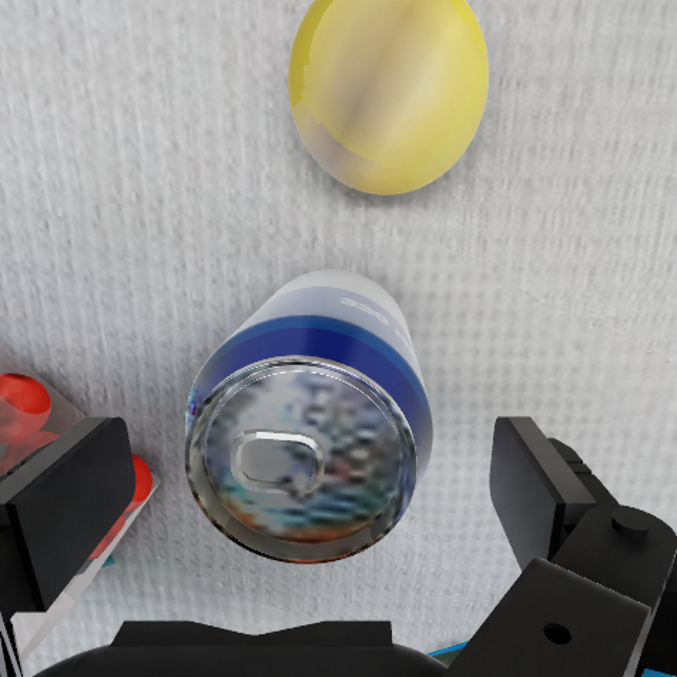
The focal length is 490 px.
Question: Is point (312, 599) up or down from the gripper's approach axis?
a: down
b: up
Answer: a

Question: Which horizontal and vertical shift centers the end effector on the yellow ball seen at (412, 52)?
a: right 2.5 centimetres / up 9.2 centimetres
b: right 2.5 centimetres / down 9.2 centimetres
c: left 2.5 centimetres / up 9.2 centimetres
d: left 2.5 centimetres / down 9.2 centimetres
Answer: a

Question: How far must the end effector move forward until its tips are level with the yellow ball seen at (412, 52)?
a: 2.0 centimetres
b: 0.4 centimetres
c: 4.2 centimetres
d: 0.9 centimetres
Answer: c

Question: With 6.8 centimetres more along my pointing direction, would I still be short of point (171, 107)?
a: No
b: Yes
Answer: b

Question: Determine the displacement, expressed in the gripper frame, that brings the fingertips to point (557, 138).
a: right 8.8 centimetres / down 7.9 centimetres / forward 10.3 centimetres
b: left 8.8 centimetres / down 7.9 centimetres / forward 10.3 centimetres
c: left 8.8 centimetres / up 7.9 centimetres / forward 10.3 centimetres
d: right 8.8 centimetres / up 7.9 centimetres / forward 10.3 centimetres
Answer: d

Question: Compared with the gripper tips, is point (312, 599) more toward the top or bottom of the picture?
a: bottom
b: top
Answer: a

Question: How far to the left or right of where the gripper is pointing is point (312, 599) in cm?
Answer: left 1.5 centimetres

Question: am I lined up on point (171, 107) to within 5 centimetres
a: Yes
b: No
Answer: b

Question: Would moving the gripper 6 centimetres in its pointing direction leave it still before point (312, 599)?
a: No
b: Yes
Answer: b

